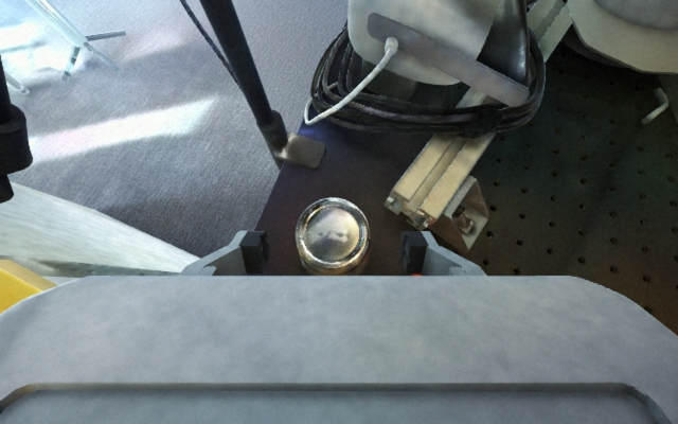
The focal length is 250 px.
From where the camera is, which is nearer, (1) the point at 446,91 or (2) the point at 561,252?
(2) the point at 561,252

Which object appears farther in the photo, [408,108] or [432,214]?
[408,108]

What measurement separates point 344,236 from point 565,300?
0.347 ft

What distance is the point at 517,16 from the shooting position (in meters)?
0.125

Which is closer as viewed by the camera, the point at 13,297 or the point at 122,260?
the point at 13,297

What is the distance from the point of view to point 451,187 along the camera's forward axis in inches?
7.37

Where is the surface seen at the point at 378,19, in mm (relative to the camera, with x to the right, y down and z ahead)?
(26, -124, 160)

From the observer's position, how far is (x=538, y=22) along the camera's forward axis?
23.7 cm

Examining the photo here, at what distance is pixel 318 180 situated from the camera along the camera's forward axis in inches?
9.70

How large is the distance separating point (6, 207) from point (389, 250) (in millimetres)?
698

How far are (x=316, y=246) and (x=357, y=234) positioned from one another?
1.08 inches

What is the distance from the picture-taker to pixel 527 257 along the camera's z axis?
21.0 centimetres

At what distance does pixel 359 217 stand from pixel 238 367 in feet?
0.369

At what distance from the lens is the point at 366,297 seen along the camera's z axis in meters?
0.080

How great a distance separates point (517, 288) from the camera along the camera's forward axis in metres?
0.084

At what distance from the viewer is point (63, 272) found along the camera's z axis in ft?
1.032

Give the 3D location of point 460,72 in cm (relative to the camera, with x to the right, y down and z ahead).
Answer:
(7.5, -8.6, 15.3)
